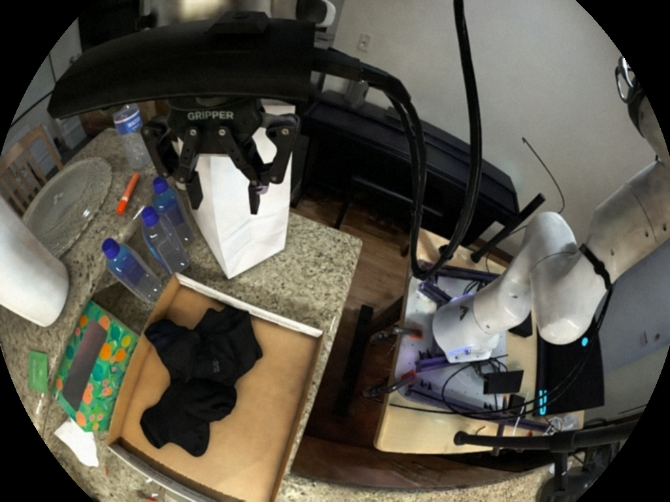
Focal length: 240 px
Distance between the green floral tissue box located at <100, 343> and the black sock located at <183, 351> please
Reply in plain English.
Answer: Best guess: 169 mm.
farther from camera: the water bottle located at <174, 250> or the surface at <262, 151>? Reply in plain English.
Answer: The water bottle located at <174, 250>, it's more distant.
Nearer to camera: the surface at <349, 102>, or the clear round disc located at <78, 186>? Reply in plain English.
Answer: That would be the clear round disc located at <78, 186>.
How far apart are the clear round disc located at <78, 186> and the water bottle located at <174, 250> in real space, point to point? Reply in plain English.
Answer: roughly 353 mm
